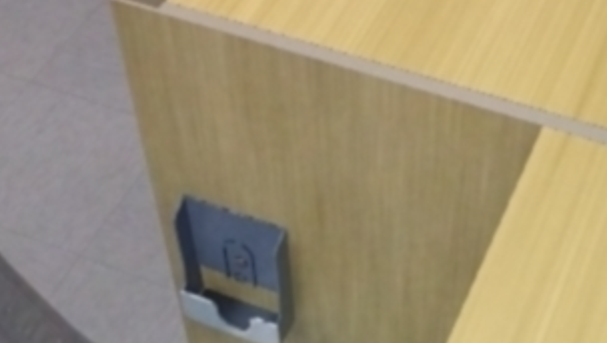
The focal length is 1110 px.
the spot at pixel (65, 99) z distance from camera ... 7ft
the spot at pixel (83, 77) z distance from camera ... 7ft
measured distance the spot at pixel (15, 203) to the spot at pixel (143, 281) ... 1ft
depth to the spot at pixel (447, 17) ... 2ft
